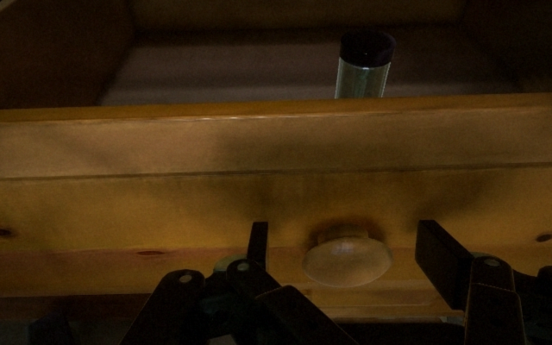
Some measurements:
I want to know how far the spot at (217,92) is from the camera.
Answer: about 38.4 cm
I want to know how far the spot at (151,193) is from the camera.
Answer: about 15.2 cm
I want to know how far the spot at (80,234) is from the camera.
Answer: about 17.5 cm
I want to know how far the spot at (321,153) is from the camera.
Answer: about 14.0 cm
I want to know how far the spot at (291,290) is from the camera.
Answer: about 9.5 cm
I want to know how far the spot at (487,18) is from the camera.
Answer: about 42.6 cm
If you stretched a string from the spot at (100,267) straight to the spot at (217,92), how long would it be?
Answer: about 23.8 cm
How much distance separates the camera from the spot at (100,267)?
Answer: about 20.1 cm
